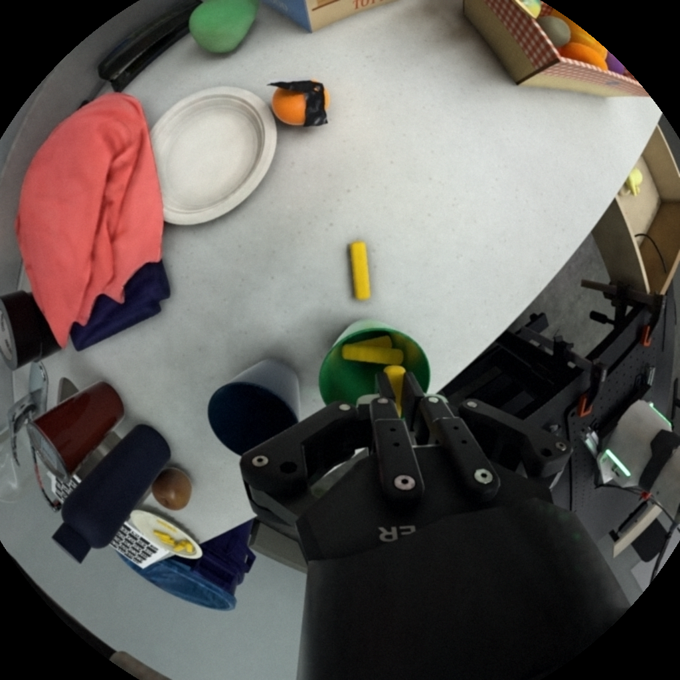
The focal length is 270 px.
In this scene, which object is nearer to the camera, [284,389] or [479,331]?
[284,389]

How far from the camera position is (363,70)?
0.177 meters

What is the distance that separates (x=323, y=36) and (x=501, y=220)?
0.283 metres

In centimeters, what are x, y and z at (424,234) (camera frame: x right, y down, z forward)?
(7.9, -9.8, 23.2)

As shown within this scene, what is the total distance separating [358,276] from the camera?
237 millimetres

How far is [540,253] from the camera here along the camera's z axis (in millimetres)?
230

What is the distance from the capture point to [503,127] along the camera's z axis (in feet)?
0.620

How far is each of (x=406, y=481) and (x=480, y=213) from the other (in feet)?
0.837

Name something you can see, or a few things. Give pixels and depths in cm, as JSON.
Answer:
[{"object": "red tumbler", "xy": [104, 405], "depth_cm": 26.3}, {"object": "pink cloth", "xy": [83, 248], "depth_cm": 18.7}, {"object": "white plate", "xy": [226, 147], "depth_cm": 20.5}, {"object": "dark blue bottle", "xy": [141, 449], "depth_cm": 26.8}]

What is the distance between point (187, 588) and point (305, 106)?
173.6cm

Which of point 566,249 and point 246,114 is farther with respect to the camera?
point 566,249

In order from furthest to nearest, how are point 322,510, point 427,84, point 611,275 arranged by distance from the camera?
point 611,275, point 427,84, point 322,510

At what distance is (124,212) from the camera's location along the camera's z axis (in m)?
0.193

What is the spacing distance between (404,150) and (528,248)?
0.164 meters

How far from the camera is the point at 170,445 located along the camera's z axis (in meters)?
0.321

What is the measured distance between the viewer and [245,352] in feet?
0.893

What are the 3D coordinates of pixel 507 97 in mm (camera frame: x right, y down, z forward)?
(186, -270, 174)

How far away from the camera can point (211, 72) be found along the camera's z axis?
17.3 cm
